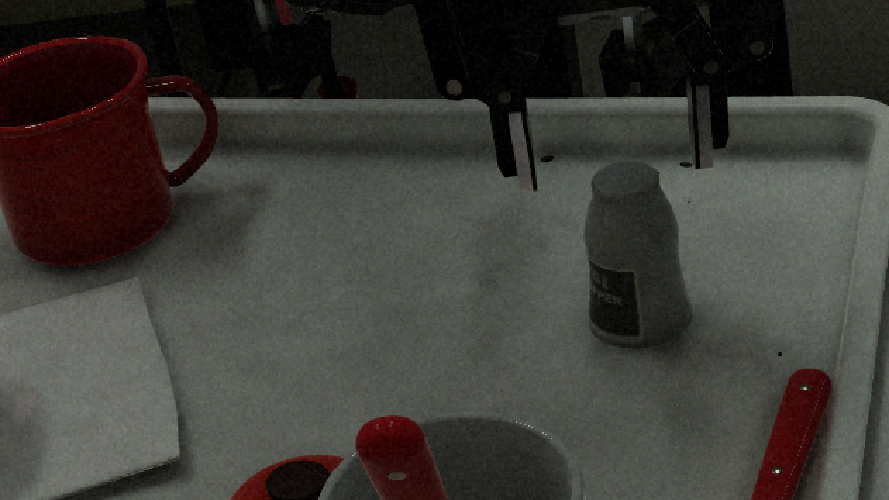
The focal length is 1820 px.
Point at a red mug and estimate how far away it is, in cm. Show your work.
Pixel: (82, 99)
Edge pixels: (52, 41), (145, 242)
Size in the image = √((145 − 52)² + (242 − 41)²) = 221 px
Actual size ≈ 11.1 cm
Depth = focal length × actual size / size in the image = 1820 × 11.1 / 221 = 91.4 cm
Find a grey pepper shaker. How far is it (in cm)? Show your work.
Pixel: (637, 297)
Edge pixels: (632, 160), (641, 347)
Size in the image = √((641 − 632)² + (347 − 160)²) = 187 px
Actual size ≈ 7.8 cm
Depth = focal length × actual size / size in the image = 1820 × 7.8 / 187 = 75.9 cm
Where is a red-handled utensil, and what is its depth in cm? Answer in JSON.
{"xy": [396, 448], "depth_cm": 44.7}
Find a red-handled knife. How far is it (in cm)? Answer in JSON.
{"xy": [795, 451], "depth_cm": 67.6}
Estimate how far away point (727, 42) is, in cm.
67.7
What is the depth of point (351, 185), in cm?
89.6
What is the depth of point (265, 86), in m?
1.009
